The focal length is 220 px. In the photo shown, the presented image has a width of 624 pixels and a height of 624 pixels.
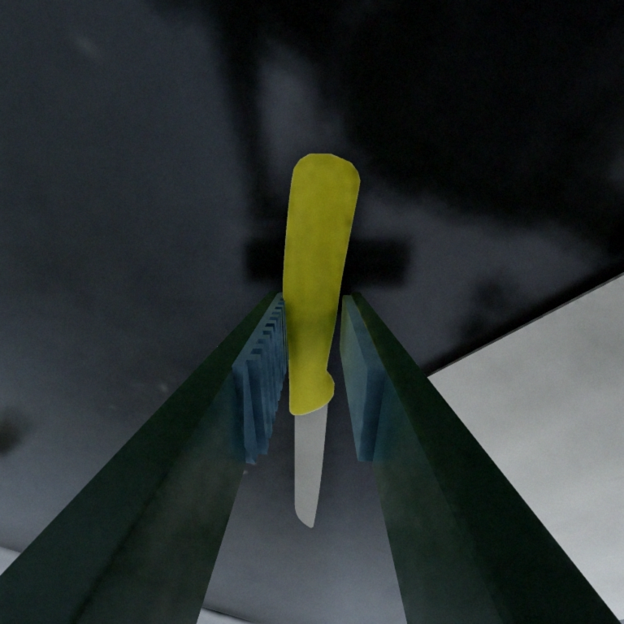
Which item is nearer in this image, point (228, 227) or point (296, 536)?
point (228, 227)

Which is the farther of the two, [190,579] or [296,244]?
[296,244]

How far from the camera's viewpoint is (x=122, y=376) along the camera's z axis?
0.12 m

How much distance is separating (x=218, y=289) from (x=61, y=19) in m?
0.10

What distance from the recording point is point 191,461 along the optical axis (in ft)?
0.09

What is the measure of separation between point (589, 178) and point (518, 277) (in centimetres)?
3.8

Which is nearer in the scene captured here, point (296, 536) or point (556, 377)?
point (556, 377)

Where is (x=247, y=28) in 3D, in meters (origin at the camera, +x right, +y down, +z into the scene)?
(-0.020, -0.089, 0.070)

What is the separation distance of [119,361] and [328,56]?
163mm

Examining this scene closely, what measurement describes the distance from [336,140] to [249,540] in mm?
276

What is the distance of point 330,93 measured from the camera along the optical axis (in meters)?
0.07

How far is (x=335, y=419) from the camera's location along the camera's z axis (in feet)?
0.42

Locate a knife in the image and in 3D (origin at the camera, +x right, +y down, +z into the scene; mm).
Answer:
(304, 280), at (-2, -10, 68)

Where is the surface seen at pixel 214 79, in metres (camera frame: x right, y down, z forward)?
(-0.033, -0.078, 0.075)

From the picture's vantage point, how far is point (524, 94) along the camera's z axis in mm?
72

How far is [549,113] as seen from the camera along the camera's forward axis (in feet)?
0.24

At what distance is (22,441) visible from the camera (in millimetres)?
152

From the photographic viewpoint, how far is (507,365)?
103 millimetres
